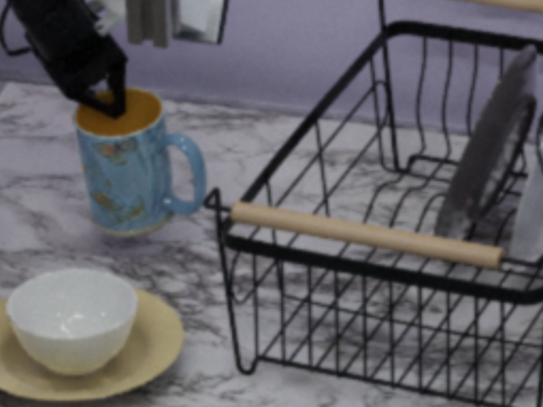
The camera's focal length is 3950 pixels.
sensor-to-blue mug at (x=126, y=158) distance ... 3.63 meters
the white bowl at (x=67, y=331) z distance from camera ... 3.58 meters
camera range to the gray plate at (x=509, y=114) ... 3.60 meters
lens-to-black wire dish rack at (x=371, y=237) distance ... 3.37 meters
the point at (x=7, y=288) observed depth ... 3.69 meters
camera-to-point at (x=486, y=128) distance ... 3.57 meters
